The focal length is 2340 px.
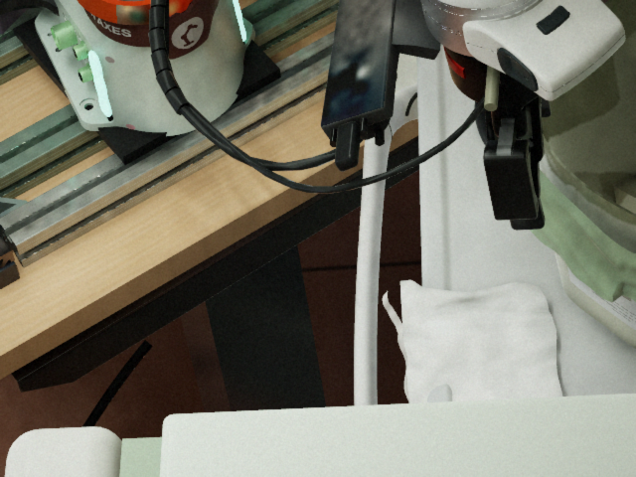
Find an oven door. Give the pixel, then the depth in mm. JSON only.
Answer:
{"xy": [369, 333], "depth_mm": 1872}

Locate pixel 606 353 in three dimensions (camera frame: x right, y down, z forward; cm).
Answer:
(21.8, 8.7, 176.4)

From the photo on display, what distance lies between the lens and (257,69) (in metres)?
2.145

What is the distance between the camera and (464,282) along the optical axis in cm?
181.7

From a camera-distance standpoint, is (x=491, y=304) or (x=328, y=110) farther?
(x=491, y=304)

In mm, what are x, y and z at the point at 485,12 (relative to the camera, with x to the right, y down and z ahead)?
(98, -133, 1370)

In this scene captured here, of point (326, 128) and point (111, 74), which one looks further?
point (111, 74)

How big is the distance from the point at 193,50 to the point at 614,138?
0.440m

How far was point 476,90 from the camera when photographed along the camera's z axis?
1.445 m

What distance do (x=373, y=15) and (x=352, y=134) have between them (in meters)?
0.089

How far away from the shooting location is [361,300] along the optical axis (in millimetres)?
1888

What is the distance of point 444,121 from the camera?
1.920 meters

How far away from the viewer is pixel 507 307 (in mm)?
1790

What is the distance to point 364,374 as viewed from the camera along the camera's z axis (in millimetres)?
1844

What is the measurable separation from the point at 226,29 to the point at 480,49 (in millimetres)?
738

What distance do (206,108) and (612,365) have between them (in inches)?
20.50

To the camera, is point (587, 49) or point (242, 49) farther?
point (242, 49)

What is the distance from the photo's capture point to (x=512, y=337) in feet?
5.814
